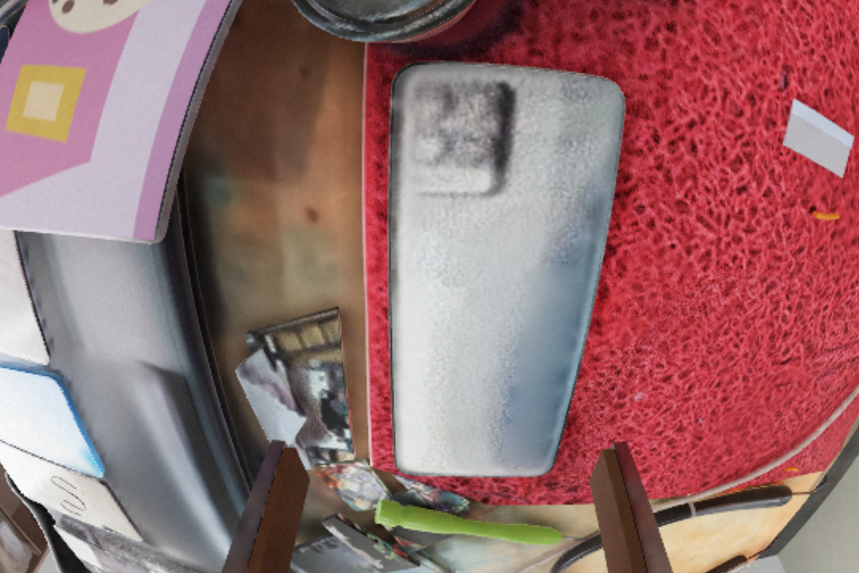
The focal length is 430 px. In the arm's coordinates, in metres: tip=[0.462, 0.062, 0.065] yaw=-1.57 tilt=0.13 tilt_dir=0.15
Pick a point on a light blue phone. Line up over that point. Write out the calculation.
Light blue phone: at (10, 415)
Going straight down, the gripper lands at: (454, 337)
Offset right in the picture ≈ -0.297 m
Offset up in the picture ≈ -0.052 m
Picture right, in the arm's axes = (cos(yaw), sin(yaw)) = (cos(-1.57), sin(-1.57)) = (0.001, -1.000)
Picture up, in the arm's axes = (-sin(yaw), cos(yaw)) = (1.000, 0.001)
Move = offset right × picture right + offset up × picture up = -0.297 × (0.001, -1.000) + (-0.052) × (1.000, 0.001) = (-0.052, 0.297) m
Target = tip + move = (0.462, 0.062) + (-0.052, 0.297) = (0.410, 0.359) m
Distance to move = √((-0.052)² + 0.297²) = 0.302 m
Lined up before the move (within 0.02 m)? 0.302 ≥ 0.02, so no
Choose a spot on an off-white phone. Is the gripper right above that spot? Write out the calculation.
Off-white phone: at (72, 491)
Going straight down, the gripper lands at: (454, 337)
Offset right in the picture ≈ -0.276 m
Offset up in the picture ≈ -0.121 m
Picture right, in the arm's axes = (cos(yaw), sin(yaw)) = (cos(-1.57), sin(-1.57)) = (0.001, -1.000)
Picture up, in the arm's axes = (-sin(yaw), cos(yaw)) = (1.000, 0.001)
Move = offset right × picture right + offset up × picture up = -0.276 × (0.001, -1.000) + (-0.121) × (1.000, 0.001) = (-0.121, 0.276) m
Target = tip + move = (0.462, 0.062) + (-0.121, 0.276) = (0.341, 0.338) m
Distance to move = √((-0.121)² + 0.276²) = 0.301 m
Lined up (within 0.02 m)? 0.301 ≥ 0.02, so no
